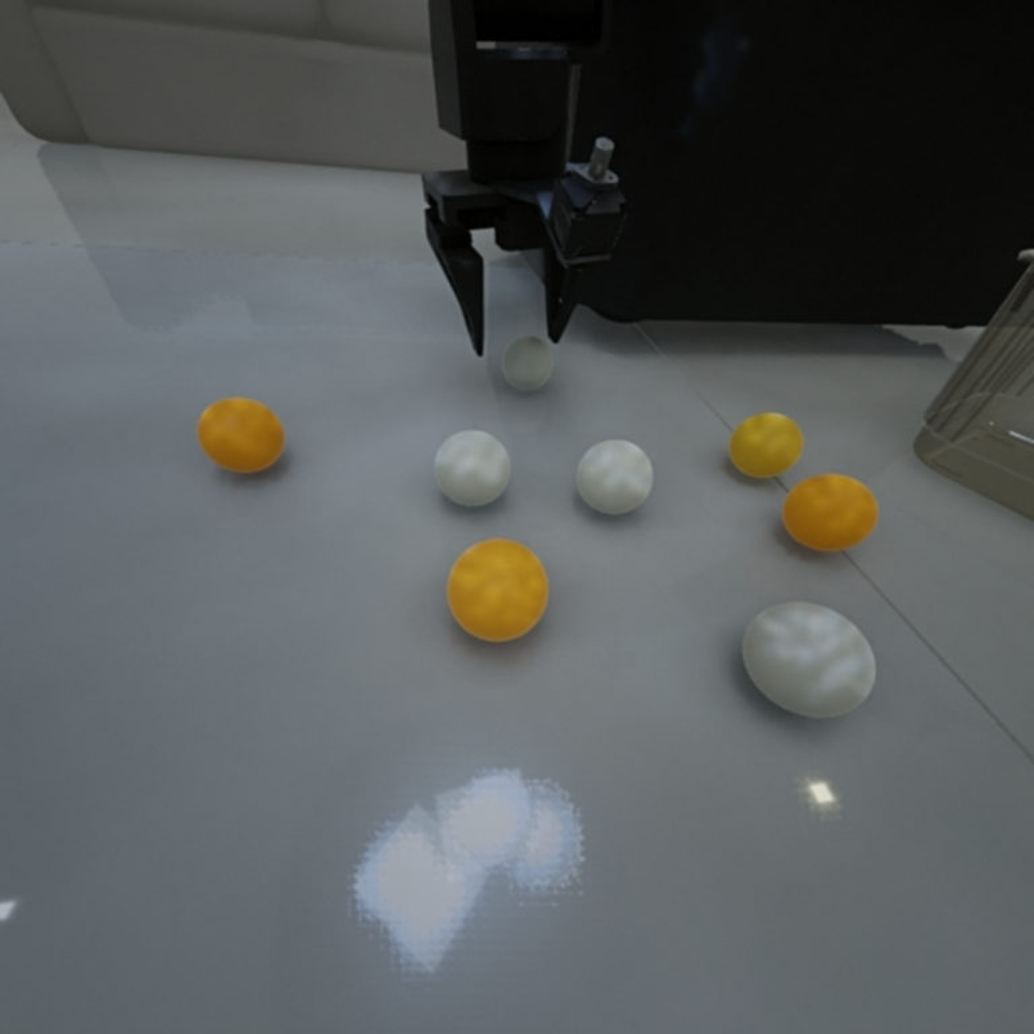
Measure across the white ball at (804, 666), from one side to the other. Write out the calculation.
Physical size ~ 3.8 cm
Edge pixels: (784, 708), (832, 611)
Size in pixels = sqrt((832 - 784)**2 + (708 - 611)**2) = 108 px
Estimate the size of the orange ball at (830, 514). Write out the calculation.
Physical size ~ 3.9 cm
Edge pixels: (830, 473), (830, 550)
Size in pixels = 550 - 473 = 77 px
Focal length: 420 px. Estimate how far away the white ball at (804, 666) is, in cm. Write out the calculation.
Distance from the camera = focal length * physical size / size in pixels = 420 * 3.8 / 108 = 14.8 cm
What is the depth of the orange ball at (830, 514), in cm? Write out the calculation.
Distance from the camera = focal length * physical size / size in pixels = 420 * 3.9 / 77 = 21.3 cm
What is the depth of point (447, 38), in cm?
18.7
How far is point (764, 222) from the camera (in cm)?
34.1
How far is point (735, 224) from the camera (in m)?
0.338
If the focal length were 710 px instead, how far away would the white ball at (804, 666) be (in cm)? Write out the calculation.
Distance from the camera = focal length * physical size / size in pixels = 710 * 3.8 / 108 = 25.0 cm
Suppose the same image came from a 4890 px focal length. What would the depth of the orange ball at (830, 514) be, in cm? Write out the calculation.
Distance from the camera = focal length * physical size / size in pixels = 4890 * 3.9 / 77 = 247.7 cm
